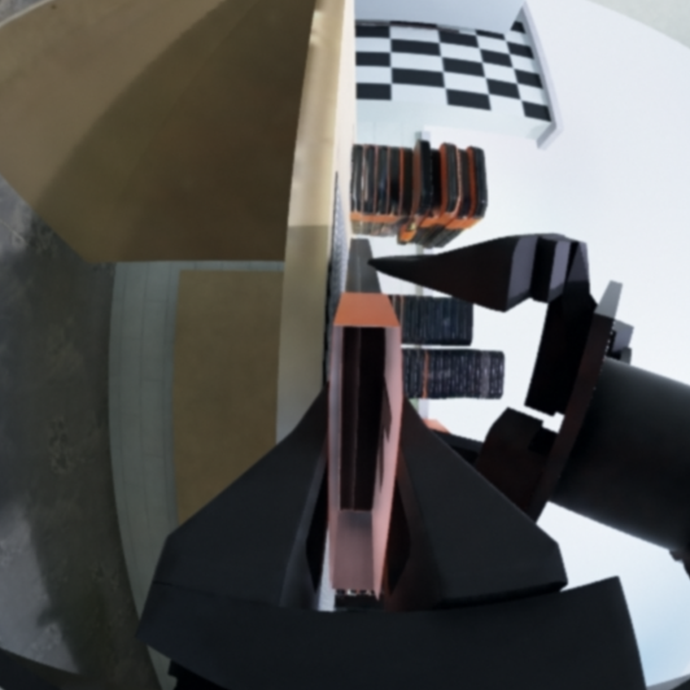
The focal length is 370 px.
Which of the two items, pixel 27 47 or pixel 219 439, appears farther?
pixel 219 439

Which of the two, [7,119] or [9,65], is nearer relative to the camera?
[9,65]

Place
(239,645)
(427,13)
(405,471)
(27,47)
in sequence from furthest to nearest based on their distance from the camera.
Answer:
(427,13), (27,47), (405,471), (239,645)

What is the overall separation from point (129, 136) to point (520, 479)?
23.64 inches

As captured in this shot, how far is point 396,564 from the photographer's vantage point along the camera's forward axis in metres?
0.085

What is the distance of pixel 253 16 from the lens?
25.7cm

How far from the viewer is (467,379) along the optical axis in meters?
0.599

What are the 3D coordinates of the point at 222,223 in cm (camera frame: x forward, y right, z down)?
(66.7, -23.9, -23.3)

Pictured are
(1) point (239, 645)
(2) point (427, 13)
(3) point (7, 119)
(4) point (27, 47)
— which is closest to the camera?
(1) point (239, 645)

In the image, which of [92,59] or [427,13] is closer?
[92,59]

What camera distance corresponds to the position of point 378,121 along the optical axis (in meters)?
0.949

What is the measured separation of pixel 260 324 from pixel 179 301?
0.795 ft

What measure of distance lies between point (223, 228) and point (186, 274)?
12.53 inches

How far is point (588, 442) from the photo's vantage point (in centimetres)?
9.1

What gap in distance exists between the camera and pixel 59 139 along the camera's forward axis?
411 millimetres

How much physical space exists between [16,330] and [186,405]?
0.490 m

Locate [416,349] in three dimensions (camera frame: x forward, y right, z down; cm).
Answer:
(61.1, 12.0, 0.8)

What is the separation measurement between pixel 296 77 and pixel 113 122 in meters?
0.284

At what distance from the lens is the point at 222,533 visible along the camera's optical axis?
4.9 centimetres

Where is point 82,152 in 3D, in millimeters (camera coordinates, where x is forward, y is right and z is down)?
(446, -437, -309)

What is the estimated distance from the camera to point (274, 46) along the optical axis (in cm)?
29.7

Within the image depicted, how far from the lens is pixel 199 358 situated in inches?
36.81

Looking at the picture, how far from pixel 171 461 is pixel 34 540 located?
0.479 meters
